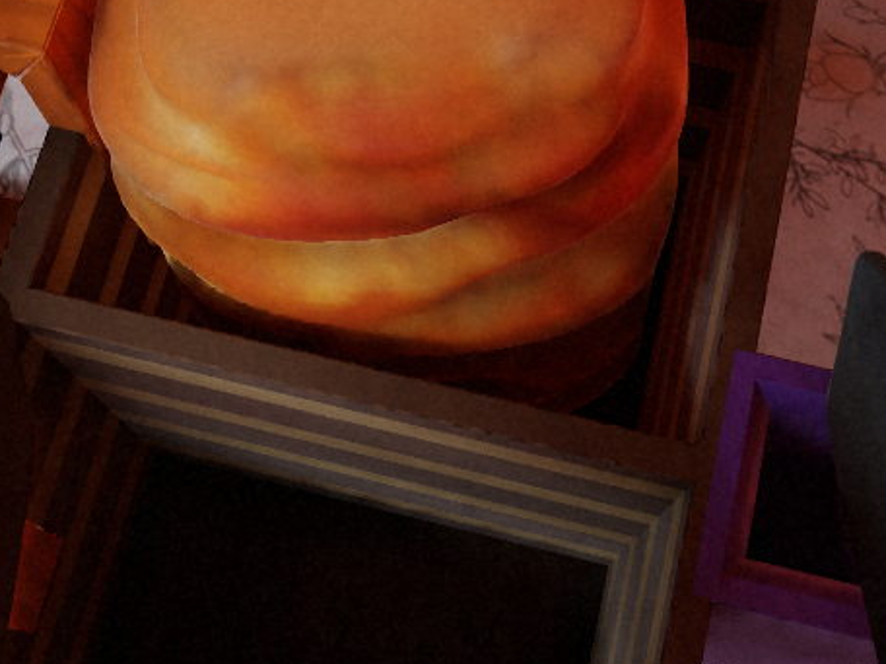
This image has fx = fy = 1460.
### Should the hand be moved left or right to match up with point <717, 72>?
right

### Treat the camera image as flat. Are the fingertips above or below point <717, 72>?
below

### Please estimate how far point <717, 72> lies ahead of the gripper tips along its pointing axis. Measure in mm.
approx. 94 mm

